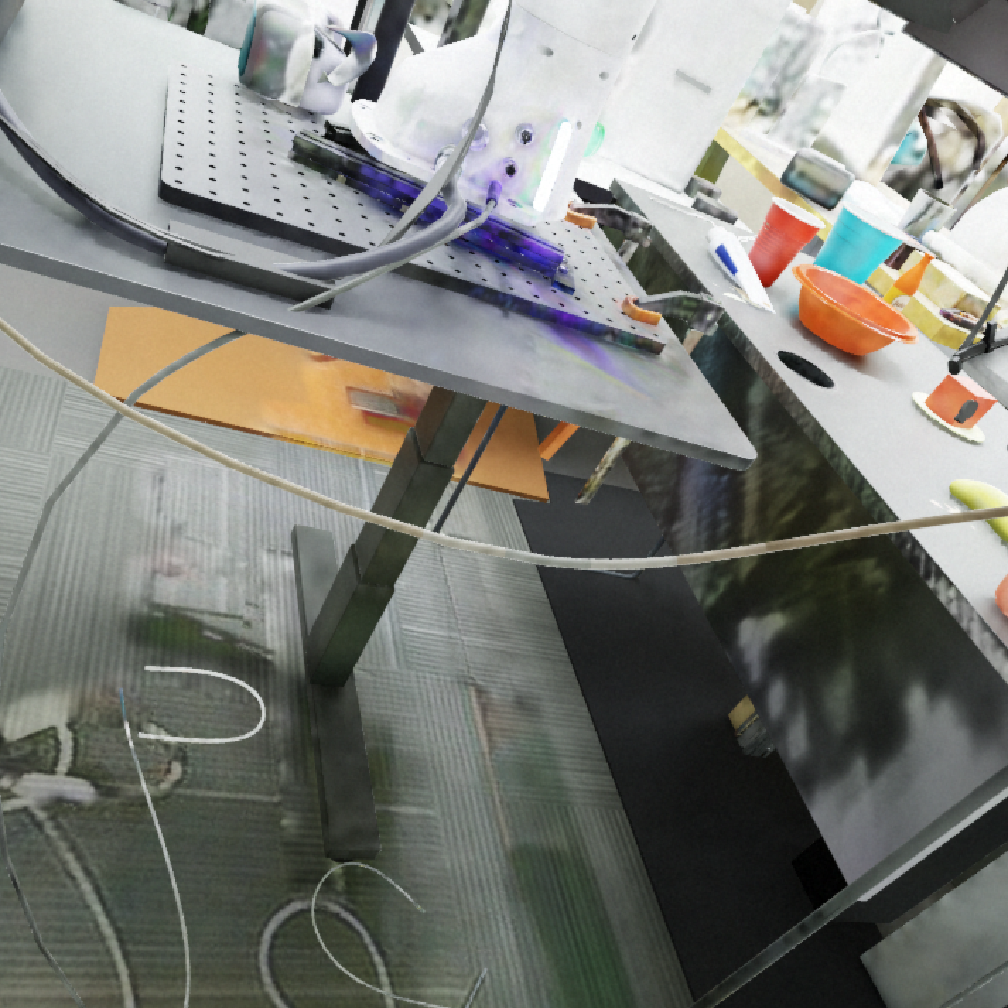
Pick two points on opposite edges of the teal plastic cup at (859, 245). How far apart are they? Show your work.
Real size ≈ 8.3 cm
Endpoints: (830, 232), (886, 259)
Size in pixels = sqrt((886 - 830)^2 + (259 - 232)^2) = 62 px
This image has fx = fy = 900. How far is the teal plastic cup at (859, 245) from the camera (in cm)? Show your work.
Distance from the camera = focal length * real size / size in pixels = 900 * 8.3 / 62 = 120.5 cm
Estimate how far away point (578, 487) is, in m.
2.164
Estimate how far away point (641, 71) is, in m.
1.782
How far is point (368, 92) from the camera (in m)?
1.022
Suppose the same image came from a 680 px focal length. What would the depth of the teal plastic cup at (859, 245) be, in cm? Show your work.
Distance from the camera = focal length * real size / size in pixels = 680 * 8.3 / 62 = 91.0 cm
